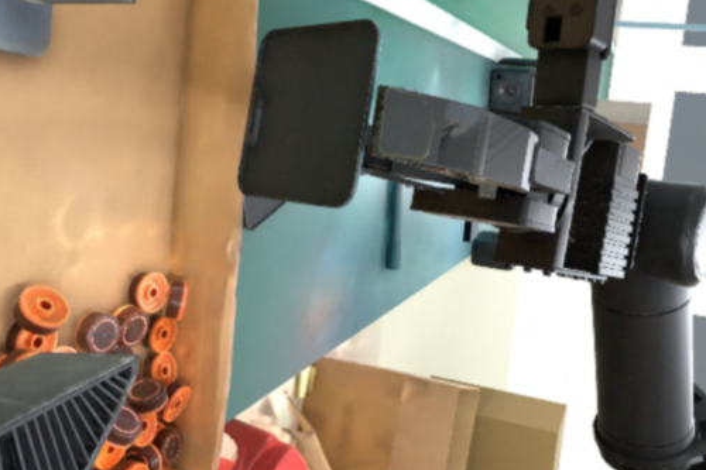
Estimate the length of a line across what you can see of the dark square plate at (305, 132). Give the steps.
True size ≈ 7.5 cm
Endpoints: (294, 203), (323, 24)
Size in pixels = √((323 - 294)² + (203 - 24)²) = 181 px
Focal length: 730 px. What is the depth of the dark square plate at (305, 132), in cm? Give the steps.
Depth = focal length · true size / size in pixels = 730 · 7.5 / 181 = 30.2 cm
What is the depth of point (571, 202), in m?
0.404
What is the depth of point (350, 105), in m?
0.285
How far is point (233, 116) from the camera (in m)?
0.498
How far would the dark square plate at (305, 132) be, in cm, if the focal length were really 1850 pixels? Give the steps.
Depth = focal length · true size / size in pixels = 1850 · 7.5 / 181 = 76.7 cm
